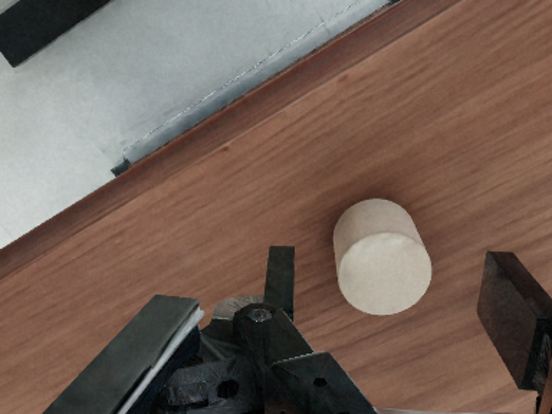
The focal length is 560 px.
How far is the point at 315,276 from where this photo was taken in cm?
20.5

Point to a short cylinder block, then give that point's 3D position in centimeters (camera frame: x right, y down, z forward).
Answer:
[384, 265], at (3.3, 1.8, 16.9)

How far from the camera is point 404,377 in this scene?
219 mm

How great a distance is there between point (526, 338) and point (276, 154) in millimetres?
97

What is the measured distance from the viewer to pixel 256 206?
196 mm

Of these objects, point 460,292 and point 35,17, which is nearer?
point 460,292

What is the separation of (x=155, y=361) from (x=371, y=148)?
11.3 cm

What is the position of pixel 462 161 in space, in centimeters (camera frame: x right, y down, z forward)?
(6.2, -1.5, 18.8)

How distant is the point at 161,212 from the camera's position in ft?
0.650

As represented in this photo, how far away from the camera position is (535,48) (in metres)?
0.175

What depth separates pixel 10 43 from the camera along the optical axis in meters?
0.882

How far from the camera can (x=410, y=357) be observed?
0.216 metres

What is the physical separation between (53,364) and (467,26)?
19.4cm

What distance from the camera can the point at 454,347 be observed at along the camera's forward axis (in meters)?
0.213

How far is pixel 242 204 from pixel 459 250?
0.079 meters

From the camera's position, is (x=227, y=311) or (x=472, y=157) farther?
(x=472, y=157)

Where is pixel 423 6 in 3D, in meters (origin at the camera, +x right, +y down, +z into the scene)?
(0.046, -0.062, 0.178)

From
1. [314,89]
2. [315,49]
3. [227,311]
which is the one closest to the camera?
[227,311]
